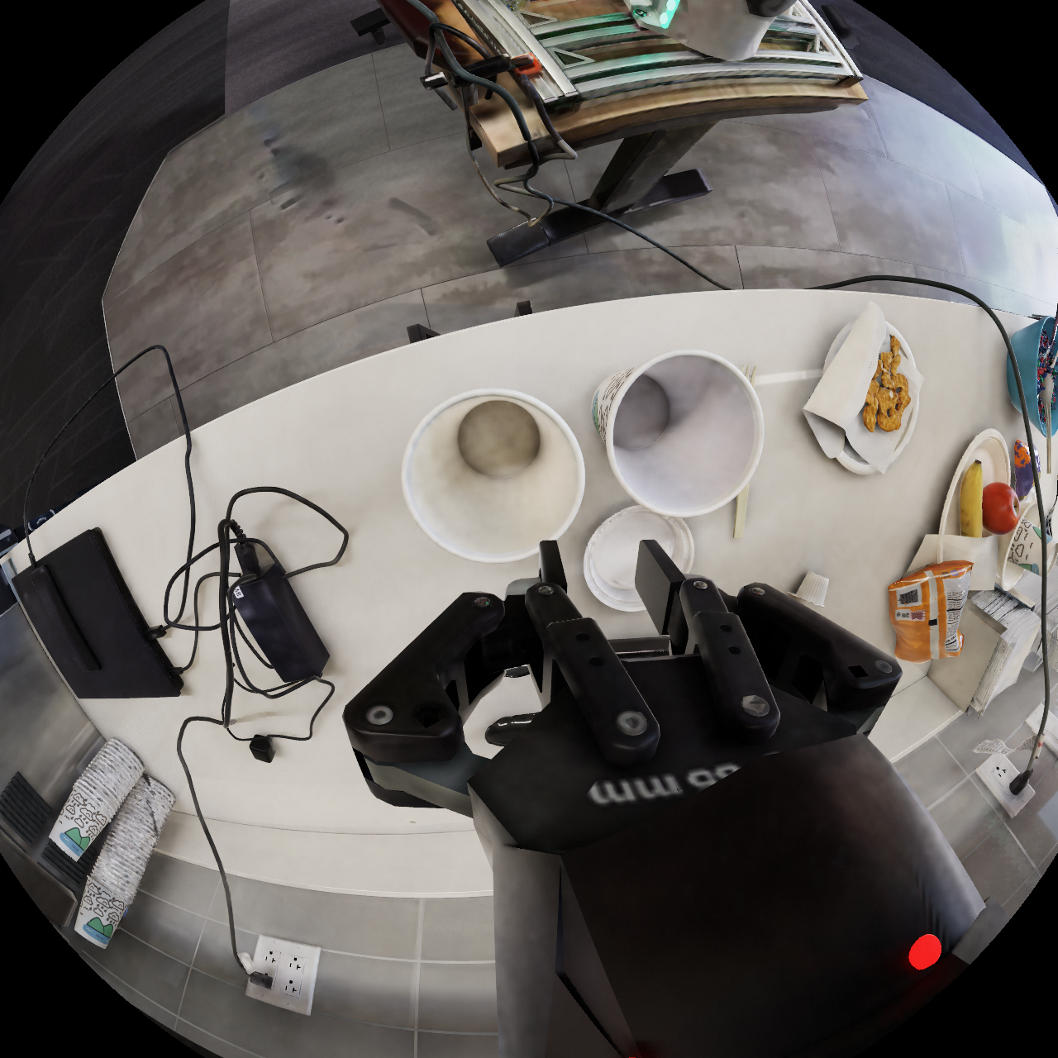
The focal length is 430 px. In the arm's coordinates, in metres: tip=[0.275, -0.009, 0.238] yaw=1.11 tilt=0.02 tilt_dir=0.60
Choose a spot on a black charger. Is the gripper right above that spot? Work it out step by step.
Black charger: at (266, 621)
Going straight down, the gripper lands at: (551, 467)
Gap right in the picture ≈ -0.247 m
Gap up in the picture ≈ -0.118 m
Picture right, in the arm's axes = (cos(yaw), sin(yaw)) = (cos(1.11), sin(1.11)) = (0.445, 0.896)
Picture up, in the arm's axes = (-sin(yaw), cos(yaw)) = (-0.896, 0.445)
Move = gap right × picture right + gap up × picture up = -0.247 × (0.445, 0.896) + (-0.118) × (-0.896, 0.445) = (-0.004, -0.274) m
Goal = tip + move = (0.275, -0.009) + (-0.004, -0.274) = (0.271, -0.283) m
Distance to move = √((-0.004)² + (-0.274)²) = 0.274 m
Lined up (within 0.02 m)? 0.274 ≥ 0.02, so no
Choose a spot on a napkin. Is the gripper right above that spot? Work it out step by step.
Napkin: at (832, 393)
Going straight down, the gripper lands at: (551, 467)
Gap right in the picture ≈ 0.224 m
Gap up in the picture ≈ 0.079 m
Picture right, in the arm's axes = (cos(yaw), sin(yaw)) = (cos(1.11), sin(1.11)) = (0.445, 0.896)
Picture up, in the arm's axes = (-sin(yaw), cos(yaw)) = (-0.896, 0.445)
Move = gap right × picture right + gap up × picture up = 0.224 × (0.445, 0.896) + 0.079 × (-0.896, 0.445) = (0.029, 0.236) m
Goal = tip + move = (0.275, -0.009) + (0.029, 0.236) = (0.304, 0.227) m
Distance to move = √(0.029² + 0.236²) = 0.238 m
Lined up (within 0.02 m)? 0.238 ≥ 0.02, so no
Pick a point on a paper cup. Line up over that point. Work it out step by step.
Paper cup: at (661, 420)
Going straight down, the gripper lands at: (551, 467)
Gap right in the picture ≈ 0.081 m
Gap up in the picture ≈ 0.040 m
Picture right, in the arm's axes = (cos(yaw), sin(yaw)) = (cos(1.11), sin(1.11)) = (0.445, 0.896)
Picture up, in the arm's axes = (-sin(yaw), cos(yaw)) = (-0.896, 0.445)
Move = gap right × picture right + gap up × picture up = 0.081 × (0.445, 0.896) + 0.040 × (-0.896, 0.445) = (0.000, 0.090) m
Goal = tip + move = (0.275, -0.009) + (0.000, 0.090) = (0.275, 0.081) m
Distance to move = √(0.000² + 0.090²) = 0.090 m
Lined up before the move (within 0.02 m)? 0.090 ≥ 0.02, so no
